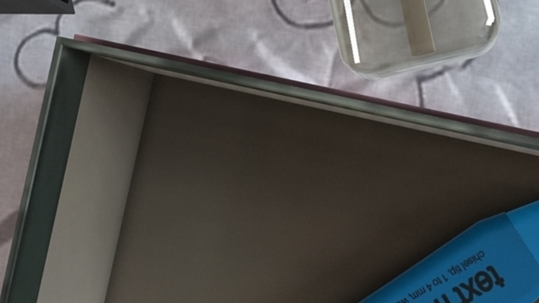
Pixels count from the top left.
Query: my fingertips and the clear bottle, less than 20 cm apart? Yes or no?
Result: Yes
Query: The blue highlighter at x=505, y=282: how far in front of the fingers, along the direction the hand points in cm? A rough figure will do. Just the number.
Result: 6
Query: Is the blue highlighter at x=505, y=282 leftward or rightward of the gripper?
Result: right
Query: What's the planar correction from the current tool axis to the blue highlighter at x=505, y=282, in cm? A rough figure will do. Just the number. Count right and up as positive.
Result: [10, -3]
